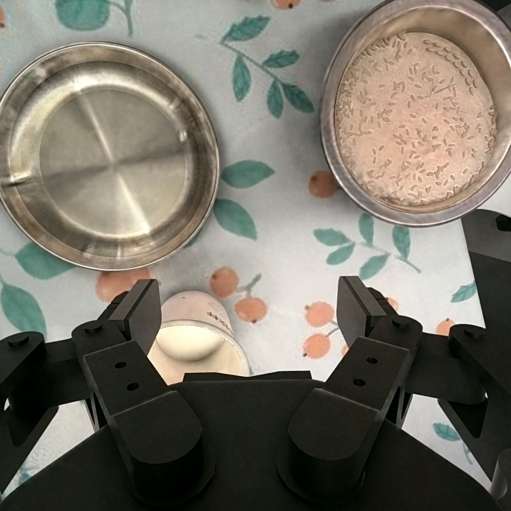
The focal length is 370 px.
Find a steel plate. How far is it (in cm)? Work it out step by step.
Position in the image: (60, 181)
Opposite edges: (110, 41), (110, 271)
Size in pixels = 271 - 41 = 230 px
Real size ≈ 13.9 cm
Depth = focal length × real size / size in pixels = 370 × 13.9 / 230 = 22.4 cm
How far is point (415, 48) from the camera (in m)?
0.231
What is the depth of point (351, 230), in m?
0.273
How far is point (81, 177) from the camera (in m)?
0.243
